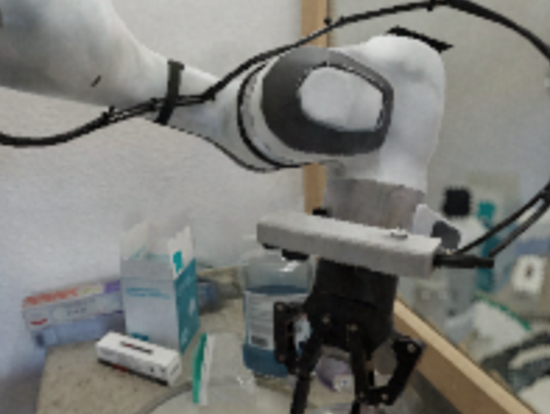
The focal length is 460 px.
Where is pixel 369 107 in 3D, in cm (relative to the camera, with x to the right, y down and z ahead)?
(7.0, -7.8, 38.4)

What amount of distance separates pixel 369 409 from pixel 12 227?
72.9 centimetres

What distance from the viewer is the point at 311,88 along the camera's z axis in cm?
36.9

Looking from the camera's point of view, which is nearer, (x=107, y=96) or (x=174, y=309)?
(x=107, y=96)

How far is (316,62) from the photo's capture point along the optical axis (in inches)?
14.54

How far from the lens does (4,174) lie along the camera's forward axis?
793 mm

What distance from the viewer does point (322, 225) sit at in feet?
1.221

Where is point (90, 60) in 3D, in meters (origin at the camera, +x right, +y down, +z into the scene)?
(-0.143, -0.112, 0.340)

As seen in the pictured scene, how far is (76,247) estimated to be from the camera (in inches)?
34.61

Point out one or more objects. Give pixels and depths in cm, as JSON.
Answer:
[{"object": "clear zip bag", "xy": [221, 362], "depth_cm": 79.1}, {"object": "denture cleanser box", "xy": [152, 314], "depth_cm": 79.2}, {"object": "small white box", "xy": [121, 351], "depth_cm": 76.3}]

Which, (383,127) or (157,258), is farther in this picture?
(157,258)

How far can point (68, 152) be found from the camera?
0.822 m

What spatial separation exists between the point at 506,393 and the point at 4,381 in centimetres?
92.0

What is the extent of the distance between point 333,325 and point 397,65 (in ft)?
0.765

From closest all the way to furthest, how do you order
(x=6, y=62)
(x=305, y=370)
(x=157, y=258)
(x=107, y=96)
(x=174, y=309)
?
1. (x=6, y=62)
2. (x=107, y=96)
3. (x=305, y=370)
4. (x=174, y=309)
5. (x=157, y=258)

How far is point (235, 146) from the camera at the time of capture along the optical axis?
471mm

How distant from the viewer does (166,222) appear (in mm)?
929

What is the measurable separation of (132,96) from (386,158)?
23.4 cm
